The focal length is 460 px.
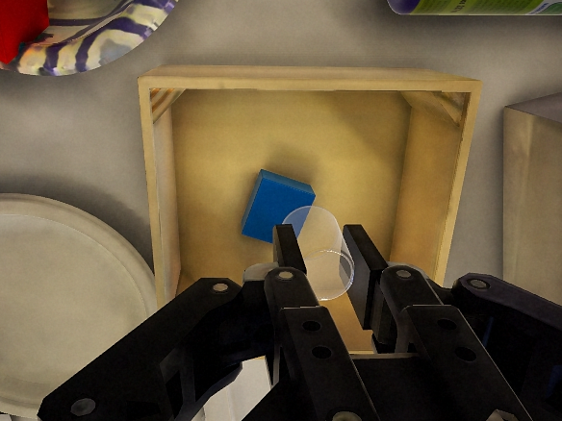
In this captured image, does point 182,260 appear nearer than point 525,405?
No

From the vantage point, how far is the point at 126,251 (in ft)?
0.795

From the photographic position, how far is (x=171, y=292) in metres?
0.224

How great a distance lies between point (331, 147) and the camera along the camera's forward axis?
247 millimetres

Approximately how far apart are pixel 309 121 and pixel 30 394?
0.788ft

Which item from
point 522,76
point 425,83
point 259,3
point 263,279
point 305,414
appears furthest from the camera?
point 522,76

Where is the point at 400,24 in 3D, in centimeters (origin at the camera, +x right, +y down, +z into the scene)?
(5.8, -9.0, 23.3)

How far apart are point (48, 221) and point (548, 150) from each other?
248 mm

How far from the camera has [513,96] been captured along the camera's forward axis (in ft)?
0.826

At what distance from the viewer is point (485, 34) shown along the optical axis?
0.784ft

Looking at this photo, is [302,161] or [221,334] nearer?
[221,334]

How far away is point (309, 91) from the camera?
0.236m

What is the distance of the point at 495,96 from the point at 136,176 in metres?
0.193

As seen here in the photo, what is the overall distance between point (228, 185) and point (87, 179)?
0.077m

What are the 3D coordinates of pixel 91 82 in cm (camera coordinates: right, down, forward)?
(-9.4, -6.4, 22.7)

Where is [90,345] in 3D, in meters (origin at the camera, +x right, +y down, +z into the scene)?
(-0.120, 0.085, 0.279)

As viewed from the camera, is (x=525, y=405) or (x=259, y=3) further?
(x=259, y=3)

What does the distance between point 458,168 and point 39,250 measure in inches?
8.70

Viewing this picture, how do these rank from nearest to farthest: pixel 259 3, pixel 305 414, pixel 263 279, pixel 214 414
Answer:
pixel 305 414, pixel 263 279, pixel 259 3, pixel 214 414

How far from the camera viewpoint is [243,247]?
0.862ft

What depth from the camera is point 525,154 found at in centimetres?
24.0

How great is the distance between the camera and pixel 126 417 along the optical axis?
3.01 inches
